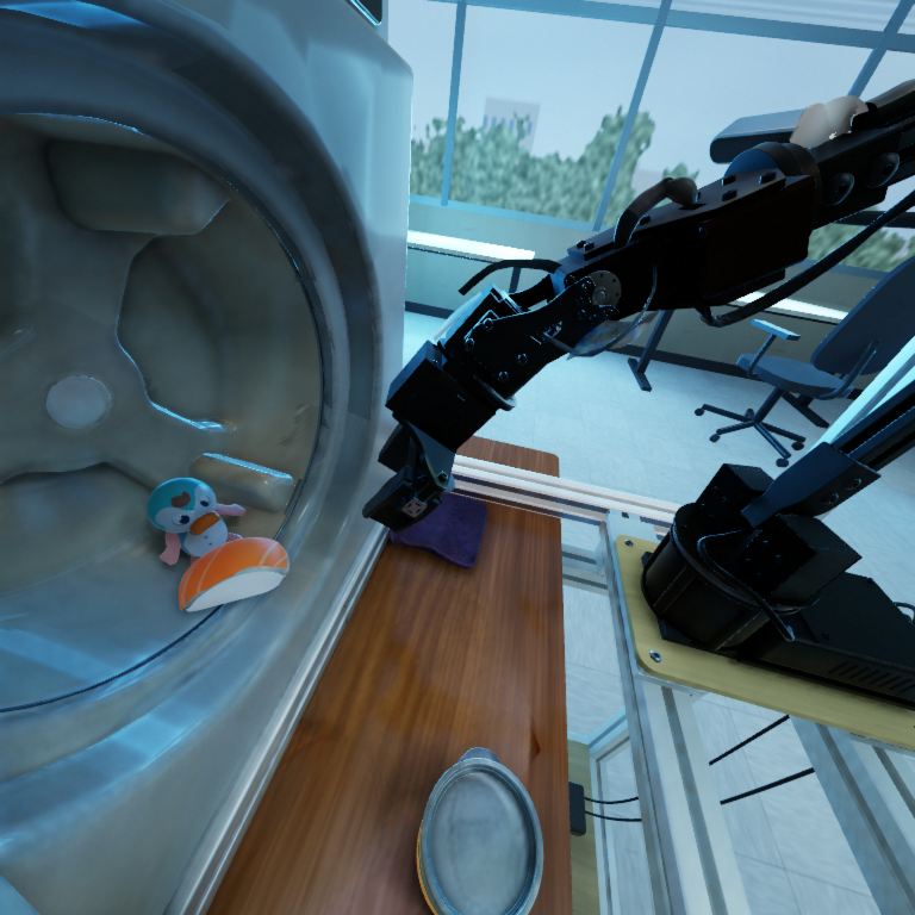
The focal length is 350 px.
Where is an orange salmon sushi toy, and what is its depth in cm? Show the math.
Location: (205, 580)
Endpoints: (223, 544), (238, 599)
Apparent size = √((238 − 223)² + (599 − 544)²) = 57 px
Actual size ≈ 3.5 cm
Depth = focal length × actual size ÷ apparent size = 350 × 3.5 ÷ 57 = 21.5 cm
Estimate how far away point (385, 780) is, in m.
0.24
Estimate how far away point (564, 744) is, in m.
0.27
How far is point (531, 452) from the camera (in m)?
0.58
